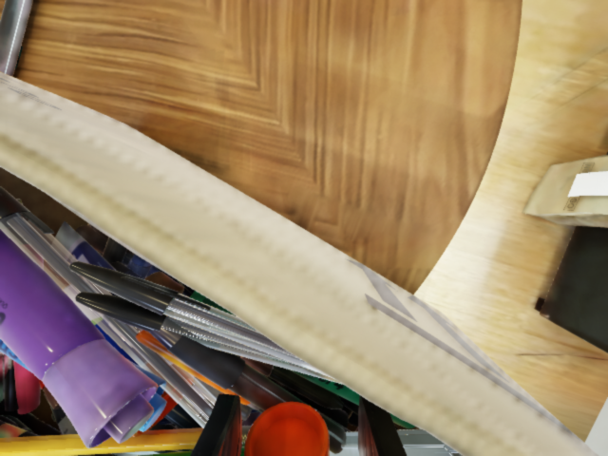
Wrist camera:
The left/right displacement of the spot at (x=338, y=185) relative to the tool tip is 22mm right.
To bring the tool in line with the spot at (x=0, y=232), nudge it left.
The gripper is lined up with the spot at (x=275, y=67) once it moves 16mm left and 151mm up.
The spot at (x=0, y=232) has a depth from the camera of 82mm.
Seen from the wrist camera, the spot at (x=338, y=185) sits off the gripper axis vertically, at 83mm up.
